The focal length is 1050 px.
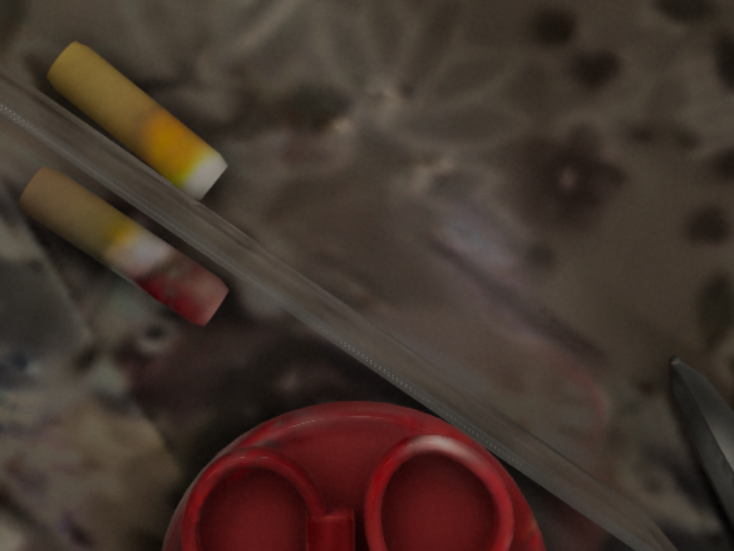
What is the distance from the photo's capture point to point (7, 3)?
116mm

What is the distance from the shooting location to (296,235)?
12.4 centimetres

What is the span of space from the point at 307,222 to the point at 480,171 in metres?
0.02

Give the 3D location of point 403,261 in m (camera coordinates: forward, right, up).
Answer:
(0.125, 0.004, 0.002)

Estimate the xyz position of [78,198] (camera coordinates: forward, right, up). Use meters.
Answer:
(0.114, -0.031, 0.008)

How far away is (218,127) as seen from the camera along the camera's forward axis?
4.75 inches

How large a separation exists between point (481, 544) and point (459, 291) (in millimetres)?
30

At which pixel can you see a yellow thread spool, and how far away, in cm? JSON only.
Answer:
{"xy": [90, 86], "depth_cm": 11.3}

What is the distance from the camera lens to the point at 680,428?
132 mm

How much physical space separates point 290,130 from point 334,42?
0.036 ft

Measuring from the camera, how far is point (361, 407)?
0.12m

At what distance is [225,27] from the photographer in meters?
0.12

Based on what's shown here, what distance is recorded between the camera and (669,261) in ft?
0.42

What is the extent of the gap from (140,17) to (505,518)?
0.230 feet

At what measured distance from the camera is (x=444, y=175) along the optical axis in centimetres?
12.4
